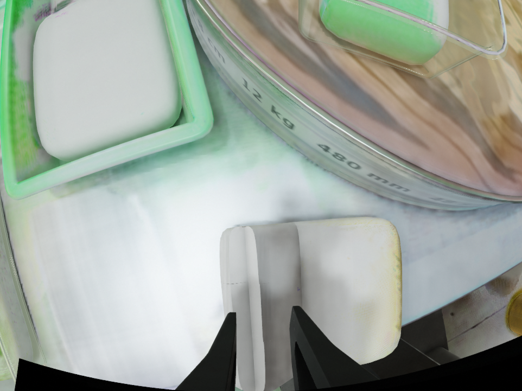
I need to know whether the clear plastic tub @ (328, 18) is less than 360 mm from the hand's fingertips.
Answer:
Yes.
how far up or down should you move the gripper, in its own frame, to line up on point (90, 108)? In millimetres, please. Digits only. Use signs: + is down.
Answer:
-68
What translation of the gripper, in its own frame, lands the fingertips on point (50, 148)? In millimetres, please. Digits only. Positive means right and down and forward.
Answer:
[-152, -42, 116]
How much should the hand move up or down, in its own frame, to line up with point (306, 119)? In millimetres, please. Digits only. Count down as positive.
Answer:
-62
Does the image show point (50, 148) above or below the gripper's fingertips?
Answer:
Above.
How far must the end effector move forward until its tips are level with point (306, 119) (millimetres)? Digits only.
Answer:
94
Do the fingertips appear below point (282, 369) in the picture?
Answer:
No.
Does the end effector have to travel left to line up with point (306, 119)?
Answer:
No.
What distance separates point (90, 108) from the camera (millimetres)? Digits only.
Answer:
213
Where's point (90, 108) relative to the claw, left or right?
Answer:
left
